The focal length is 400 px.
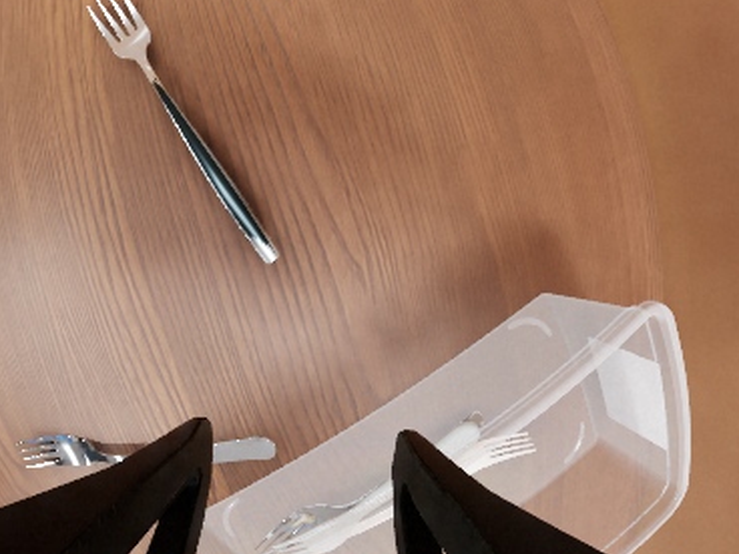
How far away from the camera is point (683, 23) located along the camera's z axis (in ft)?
0.57

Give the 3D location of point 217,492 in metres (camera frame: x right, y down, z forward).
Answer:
(-0.099, 0.145, 0.227)

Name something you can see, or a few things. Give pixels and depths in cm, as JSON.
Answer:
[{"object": "black handled metal fork", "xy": [227, 191], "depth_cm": 19.7}]

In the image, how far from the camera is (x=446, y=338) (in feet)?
0.80

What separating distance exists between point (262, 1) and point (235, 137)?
88mm

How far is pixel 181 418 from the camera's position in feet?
0.71

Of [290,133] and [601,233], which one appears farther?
[601,233]

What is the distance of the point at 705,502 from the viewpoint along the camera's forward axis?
0.23 m

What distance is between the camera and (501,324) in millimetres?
249

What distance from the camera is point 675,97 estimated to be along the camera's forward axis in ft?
0.69

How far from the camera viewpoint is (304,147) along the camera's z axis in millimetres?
210

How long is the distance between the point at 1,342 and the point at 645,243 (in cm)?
47.9

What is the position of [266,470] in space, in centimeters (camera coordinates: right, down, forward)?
(-6.5, 12.5, 23.1)

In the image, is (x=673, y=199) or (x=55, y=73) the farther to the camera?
(x=673, y=199)

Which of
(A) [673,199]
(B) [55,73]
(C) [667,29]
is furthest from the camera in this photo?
(A) [673,199]

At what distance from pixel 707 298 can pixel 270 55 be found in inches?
13.63

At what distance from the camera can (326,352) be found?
228mm

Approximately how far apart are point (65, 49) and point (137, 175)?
106 mm
